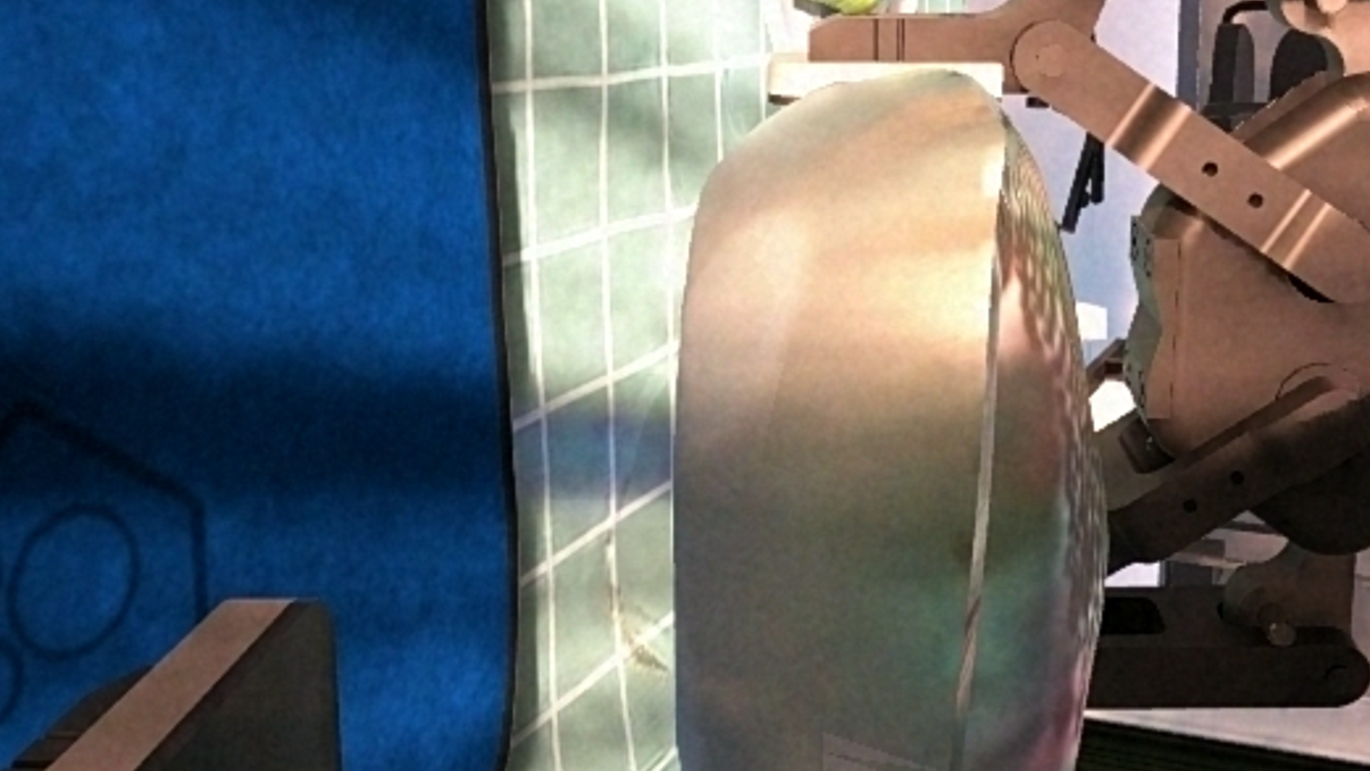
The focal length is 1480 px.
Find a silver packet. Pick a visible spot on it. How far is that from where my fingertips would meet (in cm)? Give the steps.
Where the fingertips would meet: at (886, 683), depth ≈ 12.1 cm
Silver packet: at (855, 293), depth ≈ 12.2 cm
Forward = object depth - fingertip depth = 12.2 - 12.1 = 0.1 cm
Right of the fingertips ≈ -0.2 cm
Down from the fingertips ≈ -3.2 cm
Distance = sqrt(forward^2 + right^2 + down^2) = sqrt(0.1^2 + (-0.2)^2 + (-3.2)^2) = 3.2 cm
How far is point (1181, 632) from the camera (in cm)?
26.3
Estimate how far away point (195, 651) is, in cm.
10.0
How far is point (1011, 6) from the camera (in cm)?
24.2
